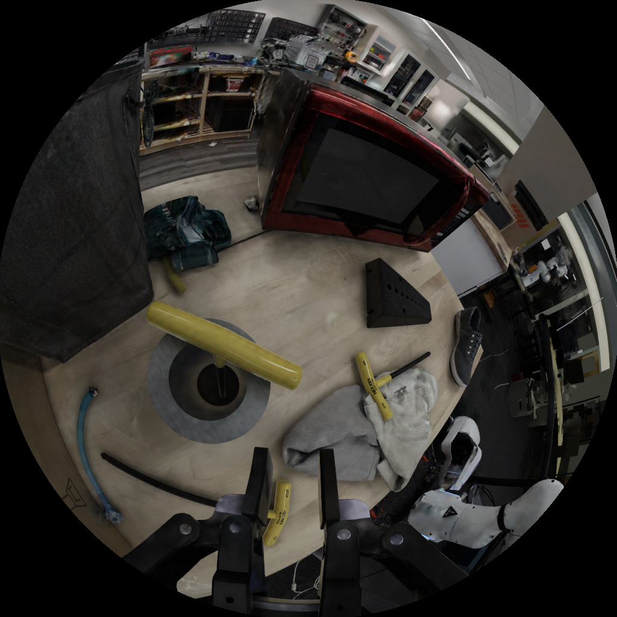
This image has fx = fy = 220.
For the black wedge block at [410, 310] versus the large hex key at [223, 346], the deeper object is the black wedge block.
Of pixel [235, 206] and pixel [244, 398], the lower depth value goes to pixel [244, 398].
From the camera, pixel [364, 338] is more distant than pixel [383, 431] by 96 millimetres.
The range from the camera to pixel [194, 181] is 393 millimetres.
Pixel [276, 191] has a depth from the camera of 292 millimetres.
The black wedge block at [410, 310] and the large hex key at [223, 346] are 398 millimetres apart.
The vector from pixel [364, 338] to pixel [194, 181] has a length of 514 millimetres.
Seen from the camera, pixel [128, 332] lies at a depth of 249 millimetres.
